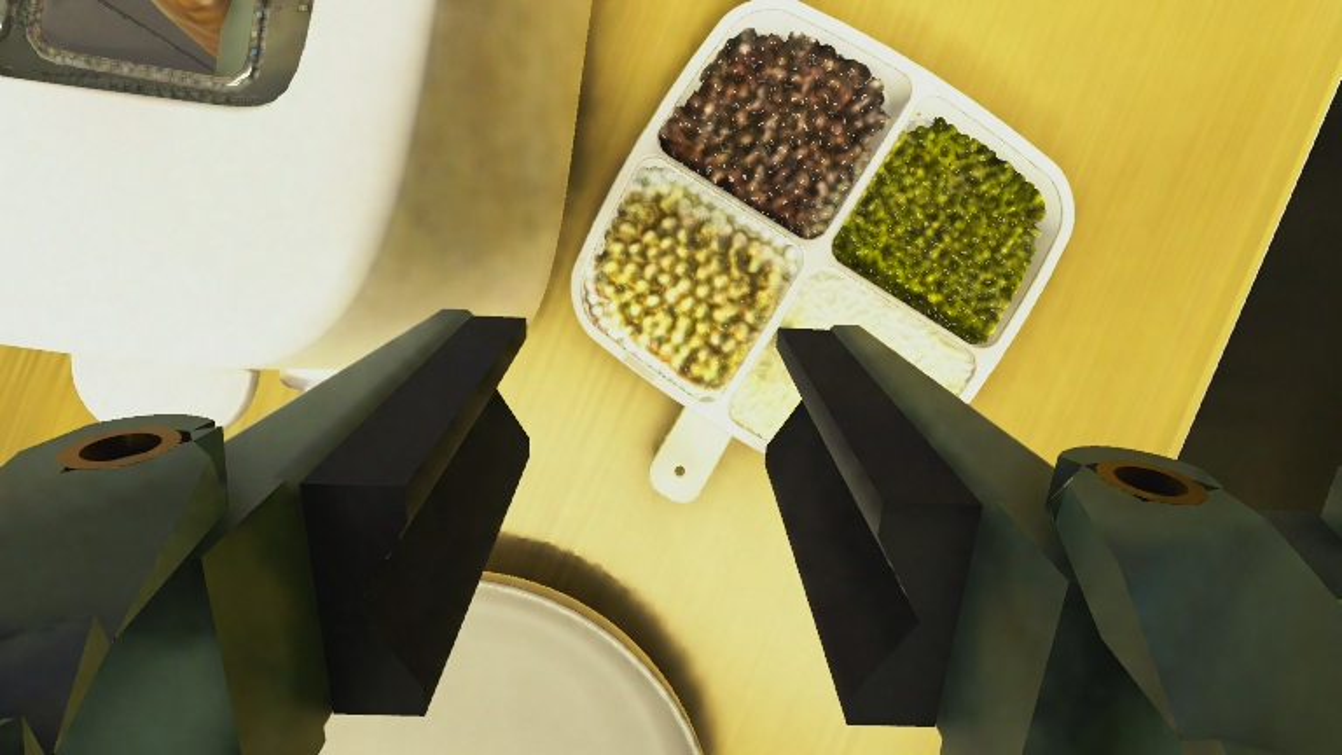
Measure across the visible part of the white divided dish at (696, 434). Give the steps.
Physical size ≈ 19.1 cm
Opposite edges: (663, 494), (931, 72)
Size in pixels = sqrt((931 - 663)^2 + (494 - 72)^2) = 500 px
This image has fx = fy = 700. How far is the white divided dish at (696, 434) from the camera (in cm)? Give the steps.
Distance from the camera = focal length * physical size / size in pixels = 700 * 19.1 / 500 = 26.7 cm
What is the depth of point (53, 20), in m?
0.131
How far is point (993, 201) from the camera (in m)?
0.279
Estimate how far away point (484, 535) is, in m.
0.078
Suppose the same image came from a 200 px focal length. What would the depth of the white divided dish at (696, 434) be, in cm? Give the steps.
Distance from the camera = focal length * physical size / size in pixels = 200 * 19.1 / 500 = 7.6 cm
